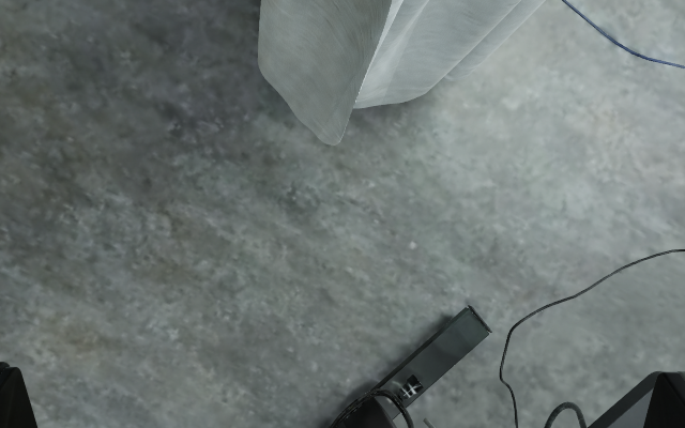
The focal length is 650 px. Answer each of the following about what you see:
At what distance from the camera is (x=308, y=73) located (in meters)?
1.038

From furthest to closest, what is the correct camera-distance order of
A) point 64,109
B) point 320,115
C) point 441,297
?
point 441,297 → point 64,109 → point 320,115

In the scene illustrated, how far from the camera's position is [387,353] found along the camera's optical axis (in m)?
1.368

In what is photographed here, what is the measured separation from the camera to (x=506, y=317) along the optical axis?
1404mm

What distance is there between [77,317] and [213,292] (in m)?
0.266

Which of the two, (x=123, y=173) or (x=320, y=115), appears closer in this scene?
(x=320, y=115)

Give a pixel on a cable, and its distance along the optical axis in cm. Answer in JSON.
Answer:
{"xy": [556, 412], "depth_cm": 68.9}

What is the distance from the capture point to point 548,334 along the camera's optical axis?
1.417 metres

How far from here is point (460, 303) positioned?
1.390 meters

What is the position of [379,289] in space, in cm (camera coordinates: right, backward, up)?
(7.7, -136.6, -15.8)

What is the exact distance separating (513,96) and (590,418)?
0.723 metres

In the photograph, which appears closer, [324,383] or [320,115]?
[320,115]

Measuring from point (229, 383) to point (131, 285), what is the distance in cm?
28.0

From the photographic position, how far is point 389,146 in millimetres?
1369

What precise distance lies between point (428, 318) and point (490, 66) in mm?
553

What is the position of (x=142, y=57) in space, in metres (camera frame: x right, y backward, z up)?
(-0.398, -1.301, 0.312)

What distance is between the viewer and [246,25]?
132.9cm

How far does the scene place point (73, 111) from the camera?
4.207 feet
